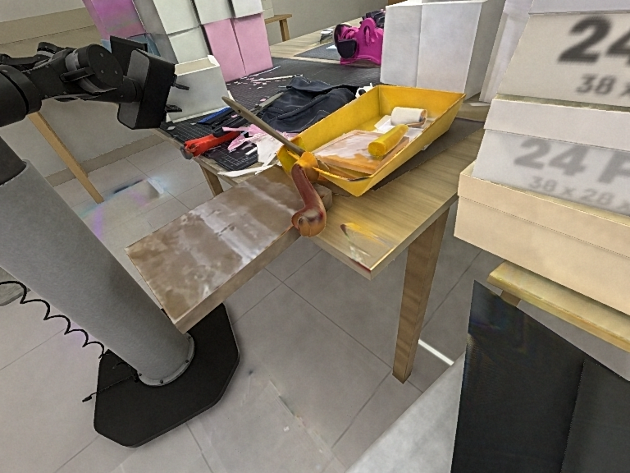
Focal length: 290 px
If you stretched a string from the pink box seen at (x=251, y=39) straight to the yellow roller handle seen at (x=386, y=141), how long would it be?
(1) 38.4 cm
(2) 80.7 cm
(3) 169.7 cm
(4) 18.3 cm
(2) 80.7 cm
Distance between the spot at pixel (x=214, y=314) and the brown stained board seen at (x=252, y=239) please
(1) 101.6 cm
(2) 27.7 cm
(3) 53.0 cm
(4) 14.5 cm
(1) 101.6 cm
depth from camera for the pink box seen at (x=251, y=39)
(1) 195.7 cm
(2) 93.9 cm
(2) 93.9 cm
